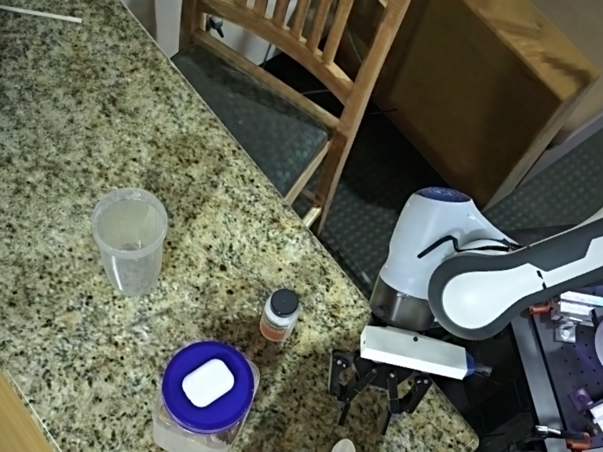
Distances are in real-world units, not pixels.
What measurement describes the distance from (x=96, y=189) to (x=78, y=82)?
0.21m

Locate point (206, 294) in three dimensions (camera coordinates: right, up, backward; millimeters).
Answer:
(-144, -105, -1304)

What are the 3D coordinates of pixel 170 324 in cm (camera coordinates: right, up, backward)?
(-19.4, -14.7, -127.5)

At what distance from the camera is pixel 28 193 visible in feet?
4.38

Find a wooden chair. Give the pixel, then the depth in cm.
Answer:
[280, 128], 185.1 cm

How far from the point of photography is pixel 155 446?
119.3 cm

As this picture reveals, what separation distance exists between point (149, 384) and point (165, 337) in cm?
7.4

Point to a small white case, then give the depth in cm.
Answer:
(211, 373), 105.1 cm

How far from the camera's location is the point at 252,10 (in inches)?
73.49

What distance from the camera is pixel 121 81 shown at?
4.764 feet

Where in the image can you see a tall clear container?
[133, 215]

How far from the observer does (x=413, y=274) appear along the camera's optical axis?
3.472ft

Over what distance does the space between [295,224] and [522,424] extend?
1.24 metres

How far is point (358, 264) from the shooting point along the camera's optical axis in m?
2.45

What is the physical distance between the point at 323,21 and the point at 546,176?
1.21 meters

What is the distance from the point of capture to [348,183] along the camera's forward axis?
8.413 ft

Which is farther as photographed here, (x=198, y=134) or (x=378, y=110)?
(x=378, y=110)

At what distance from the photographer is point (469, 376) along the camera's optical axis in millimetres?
2346

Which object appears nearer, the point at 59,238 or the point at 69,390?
the point at 69,390

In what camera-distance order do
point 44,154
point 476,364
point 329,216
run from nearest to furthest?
point 476,364
point 44,154
point 329,216

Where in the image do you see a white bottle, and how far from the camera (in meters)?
(268, 327), 1.243 meters
